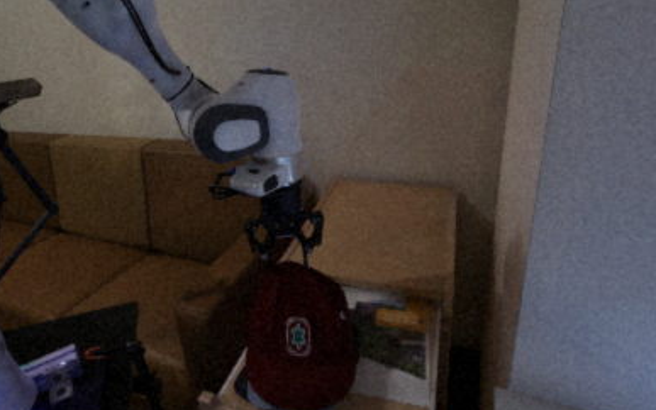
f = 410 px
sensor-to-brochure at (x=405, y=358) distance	80.8 centimetres.
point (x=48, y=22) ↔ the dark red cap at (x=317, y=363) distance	183.3 centimetres.
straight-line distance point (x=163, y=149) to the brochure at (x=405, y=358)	116.2 centimetres.
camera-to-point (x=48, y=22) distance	158.7 centimetres.
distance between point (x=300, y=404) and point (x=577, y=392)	37.0 centimetres.
